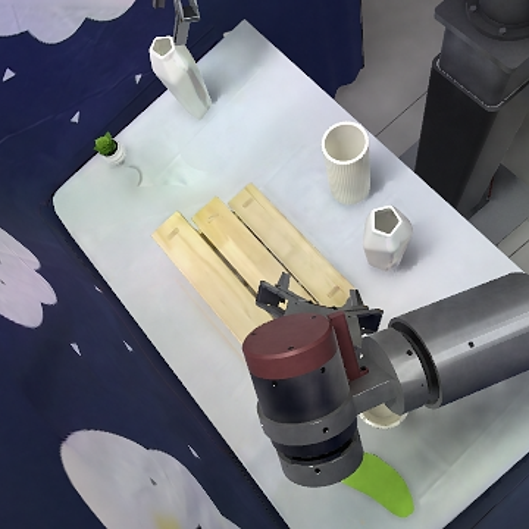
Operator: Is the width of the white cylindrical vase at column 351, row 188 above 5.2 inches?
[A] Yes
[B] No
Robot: [B]
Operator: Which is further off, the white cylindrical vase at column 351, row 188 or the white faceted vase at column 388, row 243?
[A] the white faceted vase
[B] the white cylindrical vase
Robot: [B]
